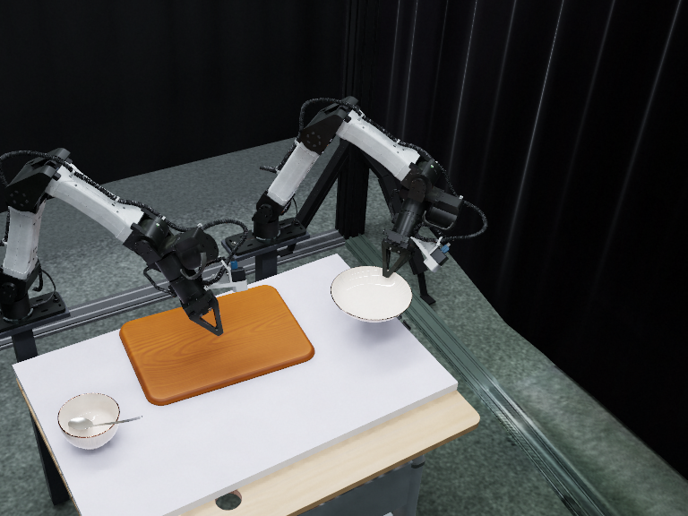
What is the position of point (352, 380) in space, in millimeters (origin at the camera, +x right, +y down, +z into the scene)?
(18, 260, 1971)

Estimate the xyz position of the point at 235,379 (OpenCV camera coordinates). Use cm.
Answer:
(-22.8, 25.4, 194.3)

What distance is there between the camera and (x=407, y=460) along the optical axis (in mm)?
1849

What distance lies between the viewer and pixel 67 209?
3.470 metres

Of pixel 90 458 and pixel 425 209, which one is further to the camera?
pixel 425 209

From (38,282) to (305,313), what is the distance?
1389 mm

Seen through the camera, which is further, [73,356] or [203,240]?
[73,356]

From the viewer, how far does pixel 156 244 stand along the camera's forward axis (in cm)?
181.3

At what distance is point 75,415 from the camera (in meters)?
1.824

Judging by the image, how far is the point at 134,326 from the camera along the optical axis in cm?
204.4

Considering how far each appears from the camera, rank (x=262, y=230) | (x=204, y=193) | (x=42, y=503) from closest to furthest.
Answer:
(x=262, y=230), (x=42, y=503), (x=204, y=193)

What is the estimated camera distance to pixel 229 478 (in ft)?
5.757

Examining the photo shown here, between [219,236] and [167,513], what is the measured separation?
178.6 cm

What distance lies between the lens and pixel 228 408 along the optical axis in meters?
1.892

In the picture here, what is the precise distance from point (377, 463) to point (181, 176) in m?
2.112

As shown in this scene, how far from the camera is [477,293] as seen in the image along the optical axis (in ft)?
10.534

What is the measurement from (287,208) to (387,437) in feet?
2.319

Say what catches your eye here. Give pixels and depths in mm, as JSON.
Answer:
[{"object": "brown wooden tray", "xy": [260, 329], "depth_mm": 2058}, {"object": "white saucer plate", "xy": [356, 291], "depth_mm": 2063}, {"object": "silver metal spoon", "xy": [89, 424], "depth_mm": 1805}]
